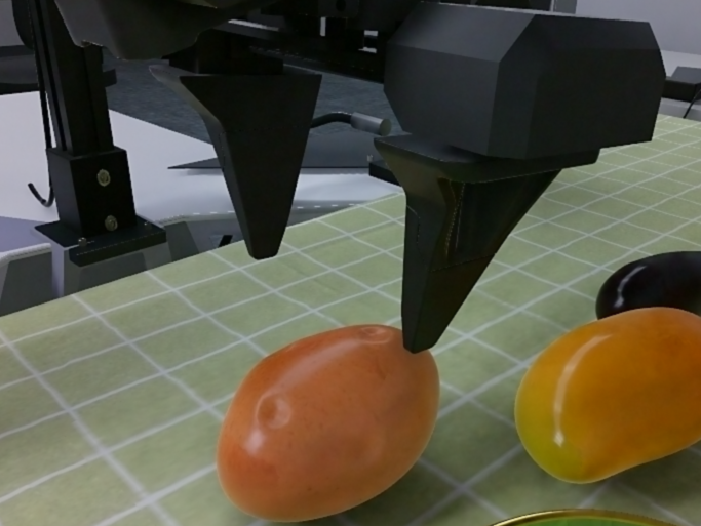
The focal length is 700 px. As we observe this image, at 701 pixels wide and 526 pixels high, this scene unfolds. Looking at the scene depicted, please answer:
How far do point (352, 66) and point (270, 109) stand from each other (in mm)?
64

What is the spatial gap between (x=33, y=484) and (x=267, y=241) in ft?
0.438

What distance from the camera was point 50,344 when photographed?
14.97 inches

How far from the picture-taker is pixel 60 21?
486 mm

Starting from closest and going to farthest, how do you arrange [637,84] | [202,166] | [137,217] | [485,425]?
1. [637,84]
2. [485,425]
3. [137,217]
4. [202,166]

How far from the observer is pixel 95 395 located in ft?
1.107

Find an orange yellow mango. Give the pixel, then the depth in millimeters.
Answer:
[653, 412], 252 millimeters

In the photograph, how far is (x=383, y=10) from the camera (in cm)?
19.0

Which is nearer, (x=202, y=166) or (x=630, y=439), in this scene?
(x=630, y=439)

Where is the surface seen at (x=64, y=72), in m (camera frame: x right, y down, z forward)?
(-0.193, -0.129, 0.498)

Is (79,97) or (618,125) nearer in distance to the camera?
(618,125)

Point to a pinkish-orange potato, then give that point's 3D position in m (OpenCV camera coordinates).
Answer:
(283, 447), at (-0.022, 0.062, 0.232)

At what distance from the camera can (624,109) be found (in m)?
0.159

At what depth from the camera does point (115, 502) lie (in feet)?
0.893

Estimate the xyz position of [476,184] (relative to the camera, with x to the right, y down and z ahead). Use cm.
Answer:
(3.5, -2.2, 19.1)

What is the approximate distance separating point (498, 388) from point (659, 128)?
2.093 feet

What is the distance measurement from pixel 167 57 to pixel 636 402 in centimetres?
20.9

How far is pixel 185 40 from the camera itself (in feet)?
0.534

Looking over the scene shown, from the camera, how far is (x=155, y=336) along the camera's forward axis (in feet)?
1.272
